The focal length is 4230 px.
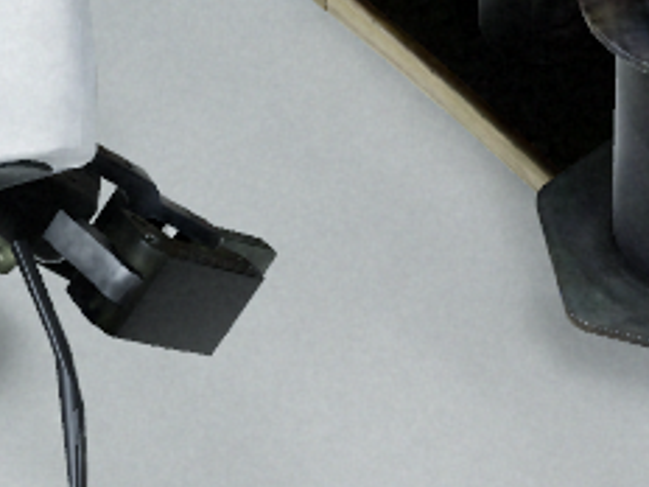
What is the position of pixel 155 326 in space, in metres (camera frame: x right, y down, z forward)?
(-0.045, 0.022, 1.117)

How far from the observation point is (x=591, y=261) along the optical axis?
1.377 meters

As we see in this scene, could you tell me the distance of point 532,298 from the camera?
1.420 meters

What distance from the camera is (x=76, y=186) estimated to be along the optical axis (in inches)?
43.92

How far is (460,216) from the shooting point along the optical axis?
144.4 centimetres

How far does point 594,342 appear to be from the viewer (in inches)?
55.42

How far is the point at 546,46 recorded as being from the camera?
1457 mm

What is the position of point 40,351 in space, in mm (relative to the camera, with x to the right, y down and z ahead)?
(-95, 36, 1413)

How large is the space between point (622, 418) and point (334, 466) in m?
0.096

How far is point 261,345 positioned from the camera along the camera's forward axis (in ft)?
4.630

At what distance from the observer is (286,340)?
141.2cm

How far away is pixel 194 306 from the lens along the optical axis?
44.33 inches

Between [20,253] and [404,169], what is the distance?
1.385 ft

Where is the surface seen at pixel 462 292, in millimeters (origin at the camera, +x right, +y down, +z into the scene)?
(47, 16, 1423)
